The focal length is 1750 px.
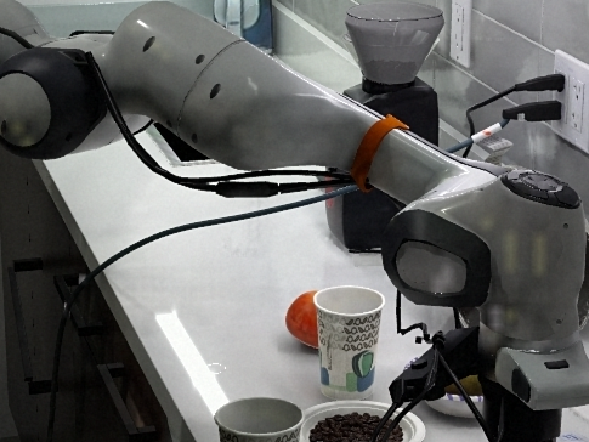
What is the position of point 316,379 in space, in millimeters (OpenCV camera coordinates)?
(26, 189, 2086)

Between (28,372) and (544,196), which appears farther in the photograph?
(28,372)

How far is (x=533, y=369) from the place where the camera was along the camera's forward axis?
1478mm

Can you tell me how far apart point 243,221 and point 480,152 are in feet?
1.220

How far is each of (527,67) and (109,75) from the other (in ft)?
3.230

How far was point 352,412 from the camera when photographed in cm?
198.3

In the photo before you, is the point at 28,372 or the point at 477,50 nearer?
the point at 477,50

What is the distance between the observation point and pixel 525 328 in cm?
149.1

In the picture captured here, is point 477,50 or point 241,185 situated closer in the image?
point 241,185

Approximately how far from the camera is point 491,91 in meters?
2.595

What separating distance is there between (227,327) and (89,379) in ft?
1.712

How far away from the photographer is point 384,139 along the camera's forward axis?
163.1 cm

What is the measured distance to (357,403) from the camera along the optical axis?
1.986m

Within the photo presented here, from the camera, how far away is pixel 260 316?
2277mm

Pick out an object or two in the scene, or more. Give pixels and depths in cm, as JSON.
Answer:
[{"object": "hopper lid", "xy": [402, 7], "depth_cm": 244.0}, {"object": "paper cup", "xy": [349, 375], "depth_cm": 201.2}]

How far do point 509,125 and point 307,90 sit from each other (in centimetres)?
98.8

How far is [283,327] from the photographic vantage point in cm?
224.2

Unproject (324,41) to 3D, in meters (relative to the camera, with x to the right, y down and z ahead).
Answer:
(0.058, -0.340, 3.323)
